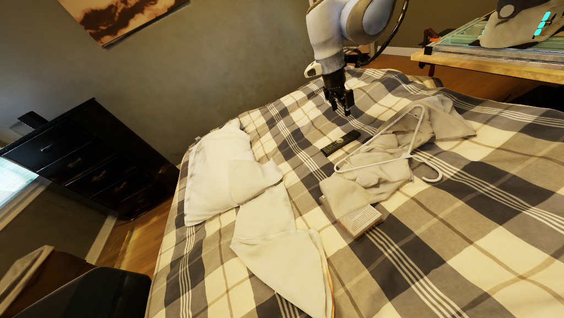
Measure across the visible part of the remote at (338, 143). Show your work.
Actual span ≈ 18.8 cm
Edge pixels: (323, 153), (358, 131)
Apparent span = √((358 - 323)² + (153 - 131)²) = 41 px
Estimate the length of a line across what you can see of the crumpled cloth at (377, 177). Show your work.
Actual span ≈ 28.7 cm
Edge pixels: (326, 199), (409, 165)
Apparent span = √((409 - 326)² + (199 - 165)²) = 90 px
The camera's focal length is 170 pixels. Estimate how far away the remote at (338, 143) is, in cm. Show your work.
Distance = focal length × actual span / apparent span = 170 × 18.8 / 41 = 78.0 cm
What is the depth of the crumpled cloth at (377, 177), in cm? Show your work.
Distance = focal length × actual span / apparent span = 170 × 28.7 / 90 = 54.2 cm
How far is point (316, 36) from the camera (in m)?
0.48
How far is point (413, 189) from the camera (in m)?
0.53
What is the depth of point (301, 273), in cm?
46.8
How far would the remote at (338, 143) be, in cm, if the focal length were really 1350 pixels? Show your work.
Distance = focal length × actual span / apparent span = 1350 × 18.8 / 41 = 619.0 cm
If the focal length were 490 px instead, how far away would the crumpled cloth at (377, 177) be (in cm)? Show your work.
Distance = focal length × actual span / apparent span = 490 × 28.7 / 90 = 156.3 cm
